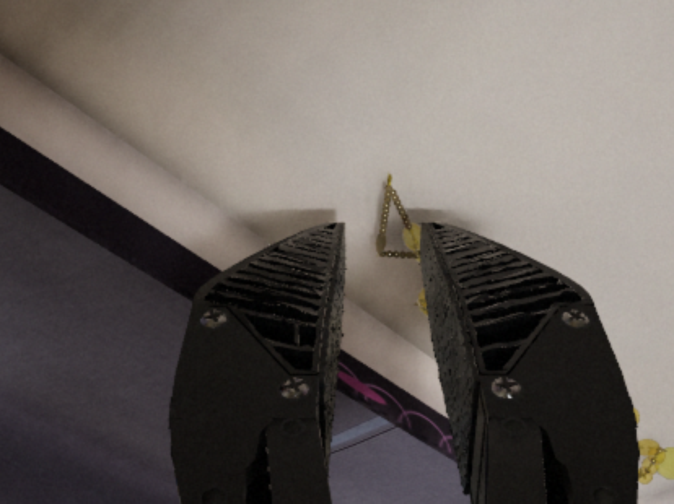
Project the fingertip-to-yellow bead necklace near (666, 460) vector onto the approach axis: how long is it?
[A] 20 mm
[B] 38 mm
B

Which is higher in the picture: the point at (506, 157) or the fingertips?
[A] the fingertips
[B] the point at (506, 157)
B

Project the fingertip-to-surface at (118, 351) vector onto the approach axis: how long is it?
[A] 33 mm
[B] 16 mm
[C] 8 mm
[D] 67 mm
A

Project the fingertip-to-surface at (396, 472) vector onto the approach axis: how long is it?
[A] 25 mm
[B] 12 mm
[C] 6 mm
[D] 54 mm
D

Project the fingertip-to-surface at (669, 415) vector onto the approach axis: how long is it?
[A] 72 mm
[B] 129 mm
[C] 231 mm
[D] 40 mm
D

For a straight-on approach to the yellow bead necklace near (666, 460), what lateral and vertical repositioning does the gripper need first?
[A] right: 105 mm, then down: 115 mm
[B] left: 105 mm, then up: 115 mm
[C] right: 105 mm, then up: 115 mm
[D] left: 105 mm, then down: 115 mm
A

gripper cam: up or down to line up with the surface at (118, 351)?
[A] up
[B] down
B

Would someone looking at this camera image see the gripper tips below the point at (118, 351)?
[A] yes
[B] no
B

